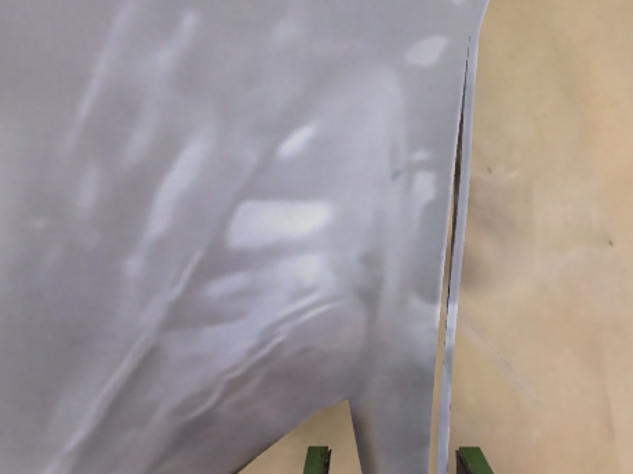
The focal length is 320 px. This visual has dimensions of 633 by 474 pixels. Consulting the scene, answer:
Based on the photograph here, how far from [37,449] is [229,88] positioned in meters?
0.113

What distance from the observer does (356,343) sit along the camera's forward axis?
0.098 metres

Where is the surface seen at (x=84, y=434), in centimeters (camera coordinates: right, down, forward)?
(-6.3, 5.4, 10.7)

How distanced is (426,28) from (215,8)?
0.187 ft

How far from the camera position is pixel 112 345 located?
9.9cm

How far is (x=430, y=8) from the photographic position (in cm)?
8.2

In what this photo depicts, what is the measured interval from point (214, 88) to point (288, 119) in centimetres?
2.0

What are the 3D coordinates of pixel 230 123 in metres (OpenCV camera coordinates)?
(-0.021, -0.031, 0.085)

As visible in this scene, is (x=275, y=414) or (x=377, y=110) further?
(x=275, y=414)

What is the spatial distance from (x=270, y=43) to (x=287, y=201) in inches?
1.65

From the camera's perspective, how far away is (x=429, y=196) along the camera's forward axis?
3.48 inches

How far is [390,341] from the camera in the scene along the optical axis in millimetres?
96

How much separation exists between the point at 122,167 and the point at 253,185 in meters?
0.032

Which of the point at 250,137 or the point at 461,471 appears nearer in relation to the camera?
the point at 250,137

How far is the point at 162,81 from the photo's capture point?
0.269 ft

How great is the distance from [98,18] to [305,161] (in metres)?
0.059

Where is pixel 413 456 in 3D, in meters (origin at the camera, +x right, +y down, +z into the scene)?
(0.030, 0.064, 0.099)

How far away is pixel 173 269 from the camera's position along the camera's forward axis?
9.4cm

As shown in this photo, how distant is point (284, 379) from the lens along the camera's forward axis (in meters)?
0.104

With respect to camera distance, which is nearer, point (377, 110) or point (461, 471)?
point (377, 110)

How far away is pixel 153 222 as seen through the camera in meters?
0.090
